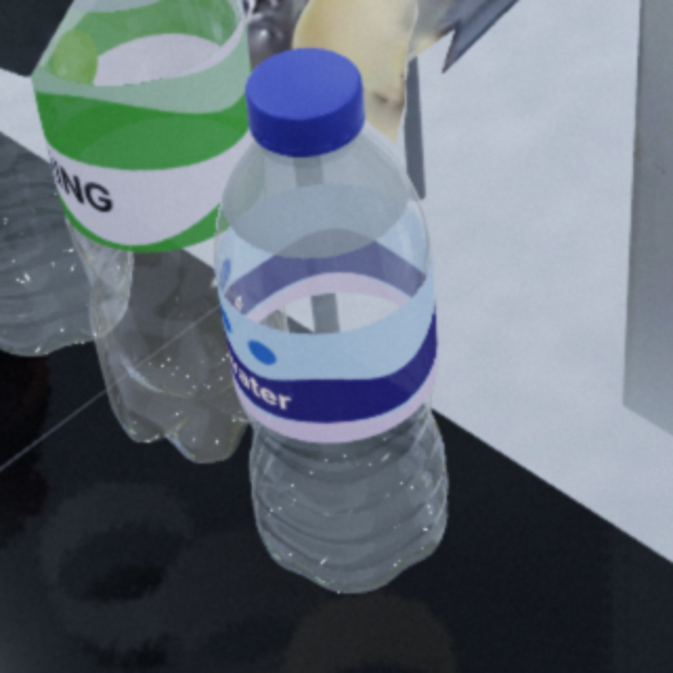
### How far is the point at <235, 667> located from the small water bottle near <326, 225>, in centimeters?
16 cm.

### How far is the point at <19, 378> located from the point at <567, 575>, in centimeters?
21 cm.

### How far is the point at <464, 548> located from the point at <565, 510>, in centimeters?
4 cm.

### How far is the point at <187, 575> located from the point at <72, 456>, in centimeters?
7 cm.

### Farther one, the small water bottle near <326, 225> or the point at <235, 667>?
The point at <235, 667>.

### Depth estimate for the point at <464, 548>, please. (in centimeters)
59 cm.

### depth from camera for the point at <187, 575>
(in centimeters)
59 cm.

